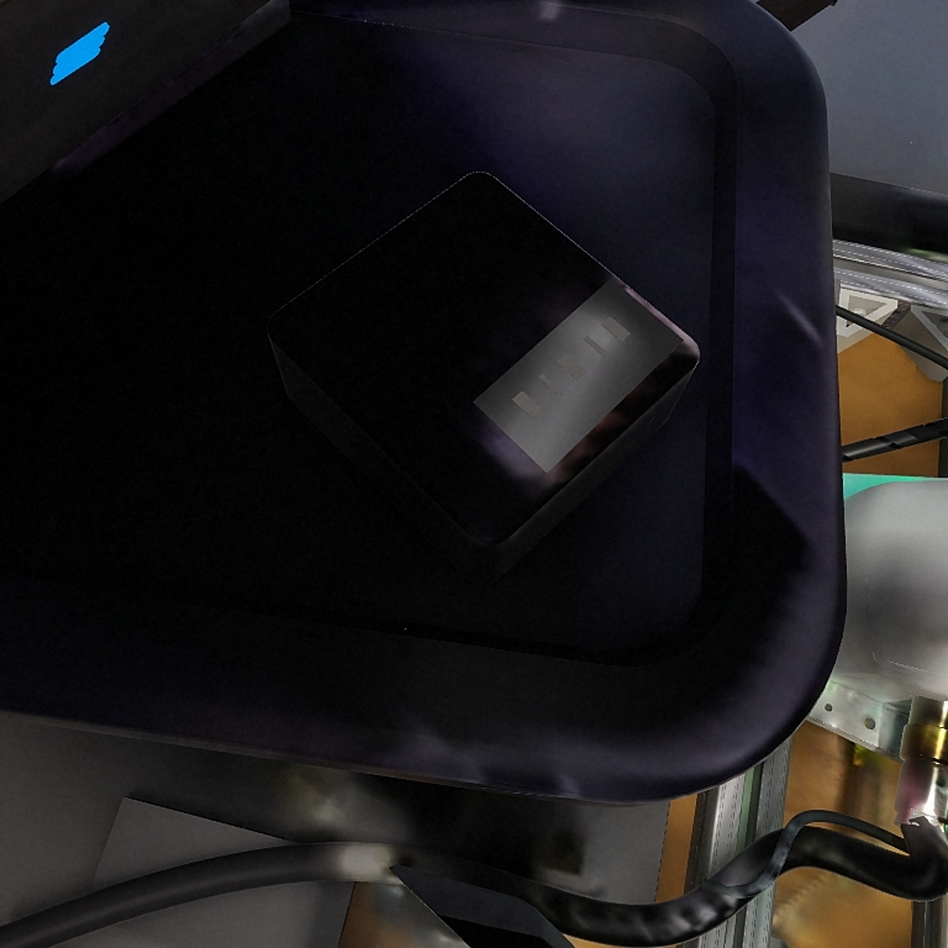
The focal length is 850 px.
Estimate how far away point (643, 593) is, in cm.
31.6
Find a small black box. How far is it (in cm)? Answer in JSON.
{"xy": [526, 375], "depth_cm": 29.5}
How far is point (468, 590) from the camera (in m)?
0.313
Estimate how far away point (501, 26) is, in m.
0.426
